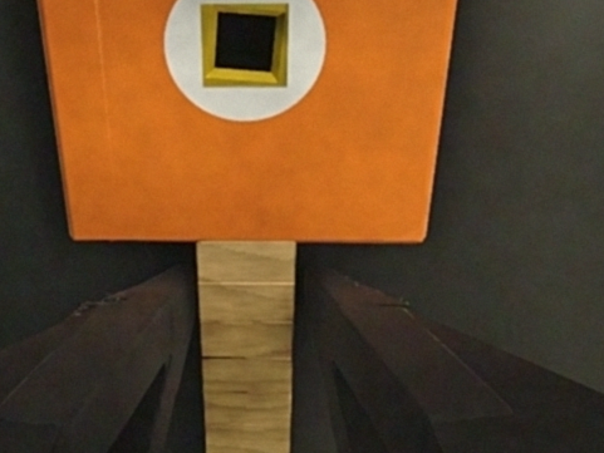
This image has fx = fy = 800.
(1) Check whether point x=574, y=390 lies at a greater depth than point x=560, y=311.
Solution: no
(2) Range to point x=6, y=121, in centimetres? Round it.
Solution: 14 centimetres
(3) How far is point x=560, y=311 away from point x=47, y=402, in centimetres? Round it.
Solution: 12 centimetres
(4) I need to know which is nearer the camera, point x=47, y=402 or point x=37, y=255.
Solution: point x=47, y=402
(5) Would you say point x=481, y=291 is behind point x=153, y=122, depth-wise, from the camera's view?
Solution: yes
